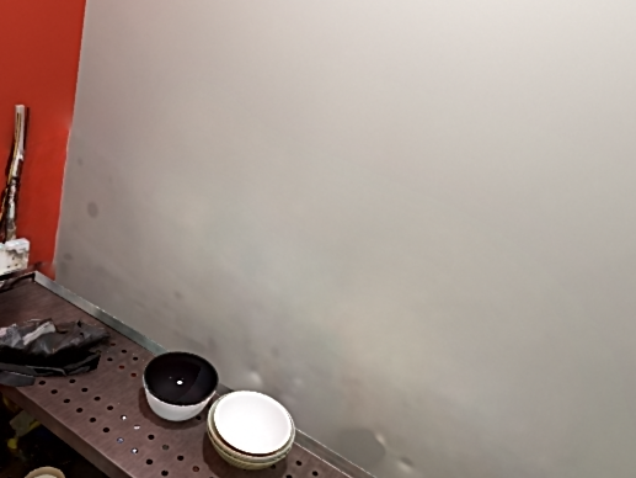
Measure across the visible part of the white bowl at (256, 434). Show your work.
Real size: about 14.3 cm
Opposite edges: (215, 424), (290, 424)
Size in pixels = 290 - 215 = 75 px
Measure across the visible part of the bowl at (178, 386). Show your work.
Real size: about 15.0 cm
Opposite edges: (144, 378), (218, 378)
Size in pixels = 218 - 144 = 74 px
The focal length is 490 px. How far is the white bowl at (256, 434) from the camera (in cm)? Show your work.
Depth = focal length * real size / size in pixels = 490 * 14.3 / 75 = 93.4 cm
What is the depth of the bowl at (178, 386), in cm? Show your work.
Depth = focal length * real size / size in pixels = 490 * 15.0 / 74 = 99.3 cm
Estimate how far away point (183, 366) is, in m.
1.065
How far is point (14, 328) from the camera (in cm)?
103.2
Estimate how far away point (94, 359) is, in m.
1.080
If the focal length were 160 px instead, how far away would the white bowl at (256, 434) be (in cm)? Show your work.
Depth = focal length * real size / size in pixels = 160 * 14.3 / 75 = 30.5 cm
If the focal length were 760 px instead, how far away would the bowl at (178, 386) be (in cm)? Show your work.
Depth = focal length * real size / size in pixels = 760 * 15.0 / 74 = 154.1 cm
